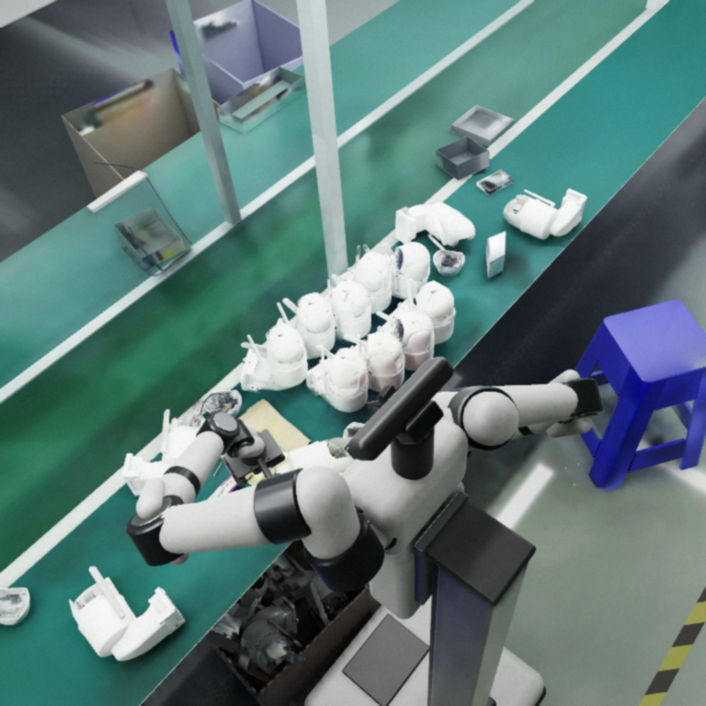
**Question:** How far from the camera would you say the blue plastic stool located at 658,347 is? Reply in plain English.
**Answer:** Its depth is about 2.16 m.

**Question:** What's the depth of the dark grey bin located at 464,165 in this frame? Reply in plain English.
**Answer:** I'd say 2.28 m.

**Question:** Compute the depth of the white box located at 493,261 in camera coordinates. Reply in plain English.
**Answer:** The camera is 1.99 m from the white box located at 493,261.

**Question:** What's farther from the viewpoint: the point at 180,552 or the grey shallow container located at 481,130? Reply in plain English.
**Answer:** The grey shallow container located at 481,130 is deeper.

